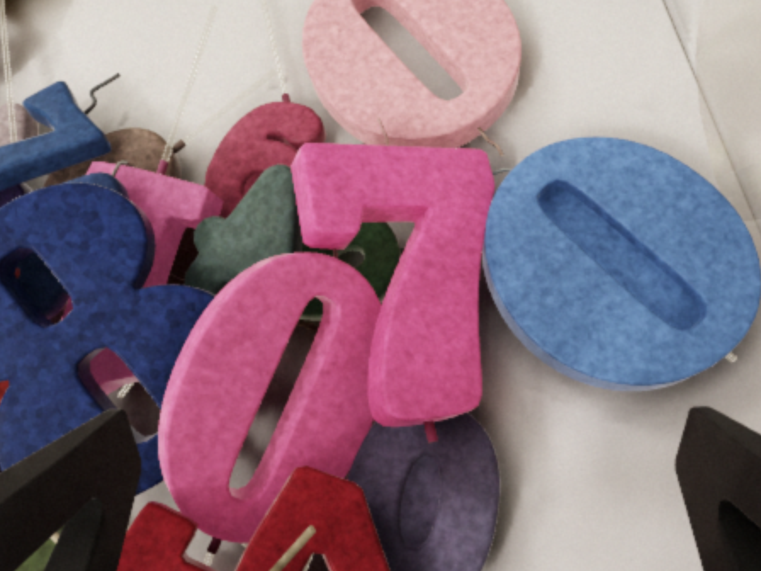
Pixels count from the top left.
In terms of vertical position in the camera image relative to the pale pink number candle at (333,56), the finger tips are further down.
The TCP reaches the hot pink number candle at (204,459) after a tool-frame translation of 5 centimetres left, 3 centimetres down and 2 centimetres forward.
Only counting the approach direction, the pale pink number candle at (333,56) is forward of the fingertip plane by 13 centimetres.
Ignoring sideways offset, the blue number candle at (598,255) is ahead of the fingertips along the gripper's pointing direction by 7 centimetres.
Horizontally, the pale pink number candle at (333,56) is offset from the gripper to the left.
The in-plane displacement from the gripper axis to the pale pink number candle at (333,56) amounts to 2 centimetres left and 4 centimetres up.
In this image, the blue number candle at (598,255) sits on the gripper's right.
